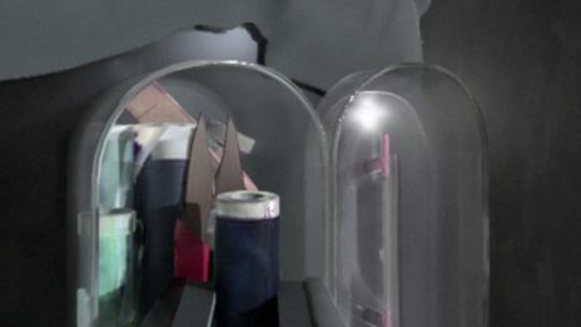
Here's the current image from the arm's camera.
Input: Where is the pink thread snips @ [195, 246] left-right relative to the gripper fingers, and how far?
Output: left: 0.6 inches
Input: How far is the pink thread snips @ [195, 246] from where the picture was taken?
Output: 6.2 inches
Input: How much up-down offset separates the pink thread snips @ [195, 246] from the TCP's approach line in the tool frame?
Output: up: 0.5 inches
